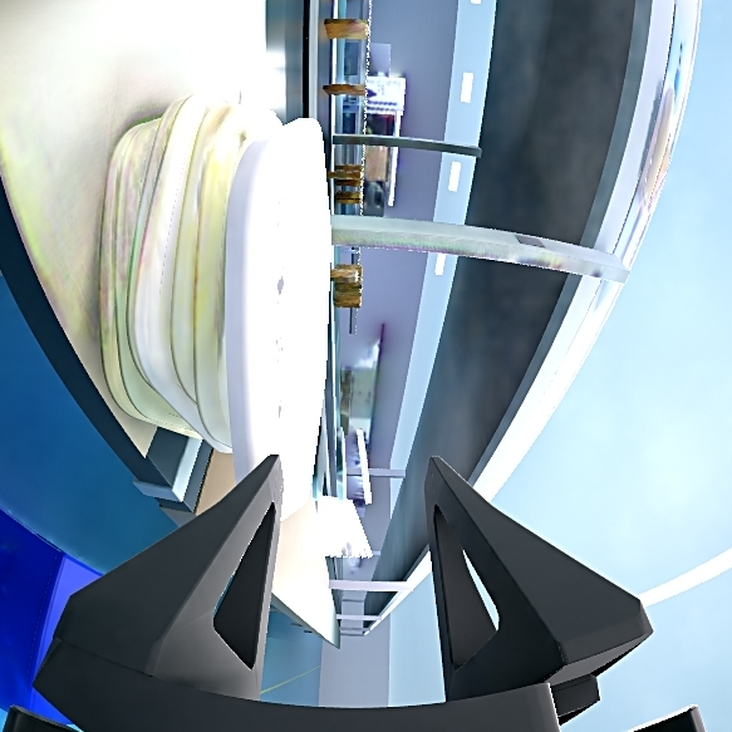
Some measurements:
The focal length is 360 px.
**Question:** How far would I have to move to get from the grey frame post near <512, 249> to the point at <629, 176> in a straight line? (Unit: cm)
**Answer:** Straight line: 23 cm.

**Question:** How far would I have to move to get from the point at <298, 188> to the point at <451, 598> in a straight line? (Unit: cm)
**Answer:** Straight line: 17 cm.

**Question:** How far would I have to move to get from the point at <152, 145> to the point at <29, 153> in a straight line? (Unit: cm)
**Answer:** Straight line: 7 cm.

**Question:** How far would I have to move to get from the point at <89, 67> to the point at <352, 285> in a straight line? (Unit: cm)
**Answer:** Straight line: 140 cm.

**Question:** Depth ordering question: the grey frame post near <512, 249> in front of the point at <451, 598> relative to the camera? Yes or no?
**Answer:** No

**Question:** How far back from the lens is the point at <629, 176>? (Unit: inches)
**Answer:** It's roughly 15 in from the lens.

